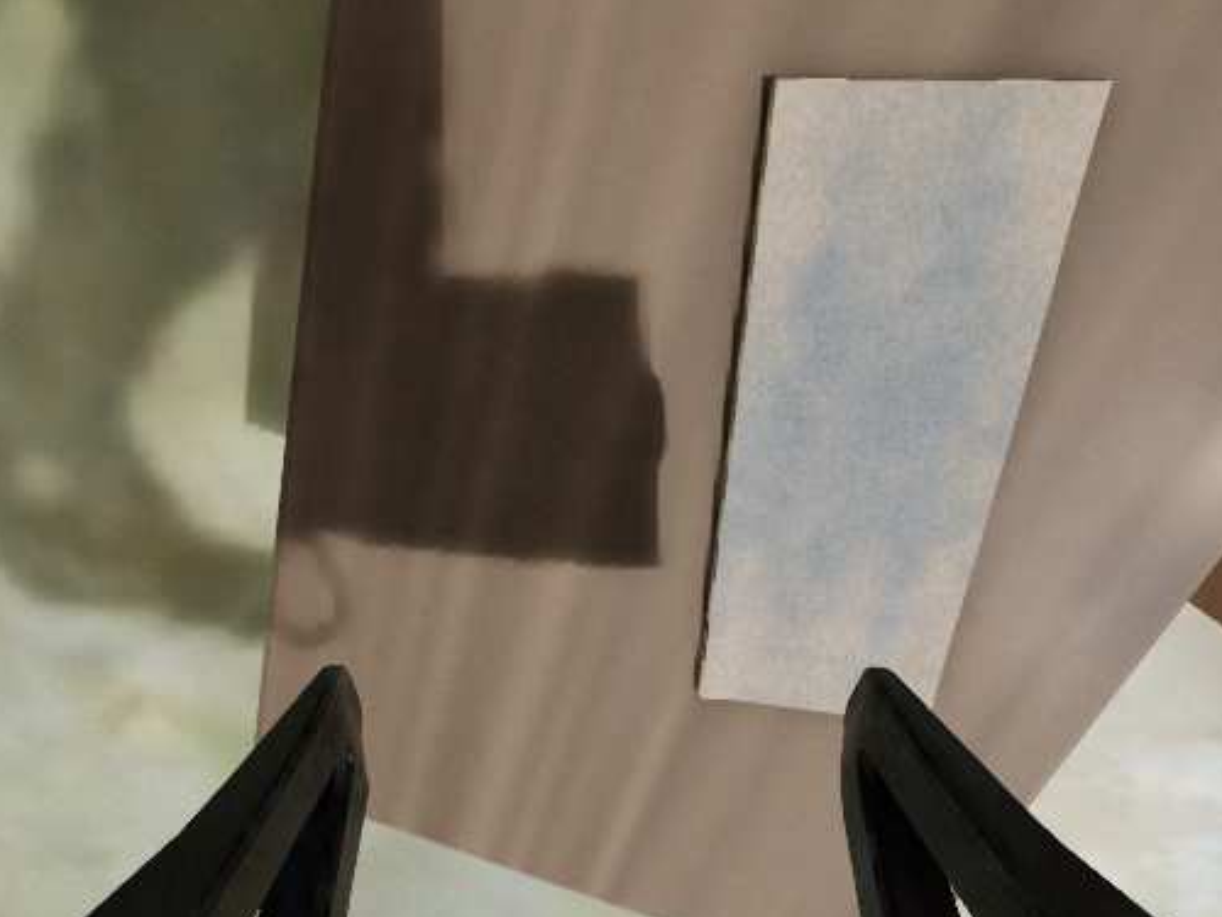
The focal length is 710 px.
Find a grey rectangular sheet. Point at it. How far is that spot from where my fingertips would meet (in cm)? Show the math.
Where the fingertips would meet: at (600, 697), depth ≈ 11.4 cm
Grey rectangular sheet: at (932, 299), depth ≈ 15.7 cm
Ahead = object depth - fingertip depth = 15.7 - 11.4 = 4.3 cm
Right of the fingertips ≈ 7.4 cm
Down from the fingertips ≈ -7.7 cm
Total distance = sqrt(ahead^2 + right^2 + down^2) = sqrt(4.3^2 + 7.4^2 + (-7.7)^2) = 11.5 cm
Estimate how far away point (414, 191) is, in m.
0.169
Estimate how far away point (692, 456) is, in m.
0.184
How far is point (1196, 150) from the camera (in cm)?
14.2
